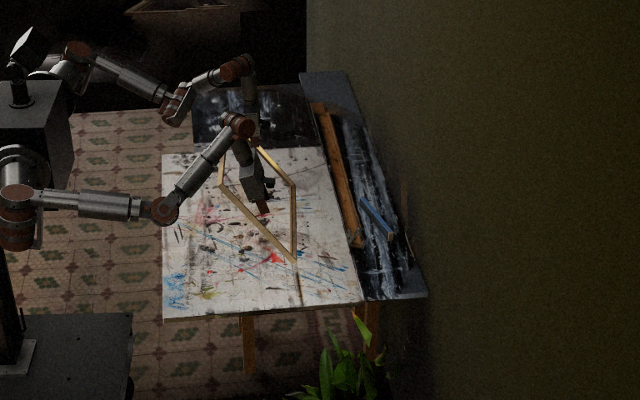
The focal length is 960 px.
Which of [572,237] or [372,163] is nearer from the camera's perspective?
[572,237]

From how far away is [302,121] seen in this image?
379.4 centimetres

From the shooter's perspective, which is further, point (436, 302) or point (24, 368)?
point (24, 368)

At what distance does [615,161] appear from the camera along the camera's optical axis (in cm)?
157.2

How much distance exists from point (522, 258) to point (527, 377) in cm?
26.2

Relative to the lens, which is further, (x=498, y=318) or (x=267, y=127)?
(x=267, y=127)

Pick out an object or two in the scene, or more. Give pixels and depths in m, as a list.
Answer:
- wooden strip [353, 231]: 3.153 m
- blue rectangular bar [387, 232]: 3.128 m
- green leafy potted plant [327, 391]: 2.656 m

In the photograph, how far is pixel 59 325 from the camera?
342.5cm

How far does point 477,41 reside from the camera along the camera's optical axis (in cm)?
226.7

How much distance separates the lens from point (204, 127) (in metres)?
3.749

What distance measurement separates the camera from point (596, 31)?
1.607m

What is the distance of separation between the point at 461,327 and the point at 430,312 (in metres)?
0.348

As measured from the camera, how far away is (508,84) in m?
2.066

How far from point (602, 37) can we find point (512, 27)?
44.0cm

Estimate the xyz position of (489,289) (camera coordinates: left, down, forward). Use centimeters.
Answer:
(-40.9, 21.6, 232.1)

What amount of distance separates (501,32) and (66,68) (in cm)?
152.3

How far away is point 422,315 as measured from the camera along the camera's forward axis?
3.069m

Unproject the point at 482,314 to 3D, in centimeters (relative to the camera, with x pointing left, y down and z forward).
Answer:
(-40.4, 28.6, 240.0)
